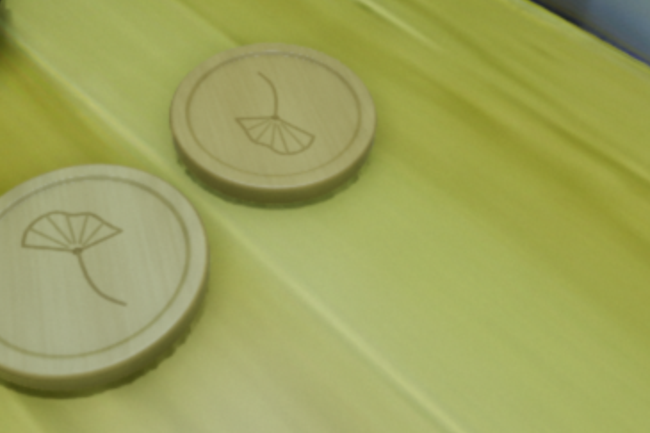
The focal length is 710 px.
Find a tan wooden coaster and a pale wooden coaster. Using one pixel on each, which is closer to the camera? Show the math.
Tan wooden coaster: pixel (323, 138), depth ≈ 25.8 cm
Pale wooden coaster: pixel (121, 284), depth ≈ 21.3 cm
Compare the depths: 21.3 < 25.8
Closer: pale wooden coaster
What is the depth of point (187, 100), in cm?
26.4
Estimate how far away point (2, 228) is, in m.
0.22
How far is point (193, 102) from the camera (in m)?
0.27
